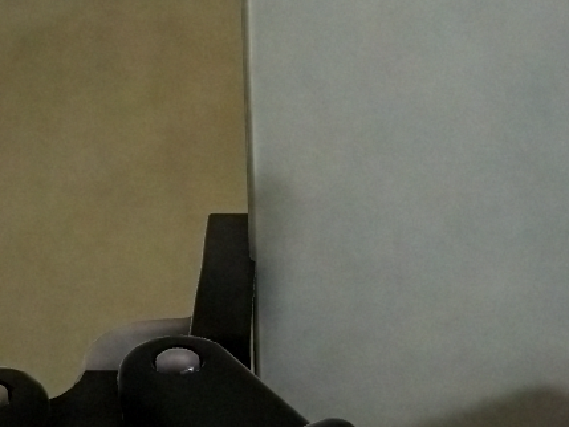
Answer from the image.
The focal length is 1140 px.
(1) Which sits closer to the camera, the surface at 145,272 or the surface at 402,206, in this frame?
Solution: the surface at 402,206
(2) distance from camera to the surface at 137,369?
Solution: around 4.6 in
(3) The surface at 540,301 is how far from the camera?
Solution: around 5.7 in
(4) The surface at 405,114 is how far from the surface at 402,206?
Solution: around 0.5 in
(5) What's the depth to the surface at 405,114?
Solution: around 5.3 in
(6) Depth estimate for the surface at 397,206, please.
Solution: around 5.5 in
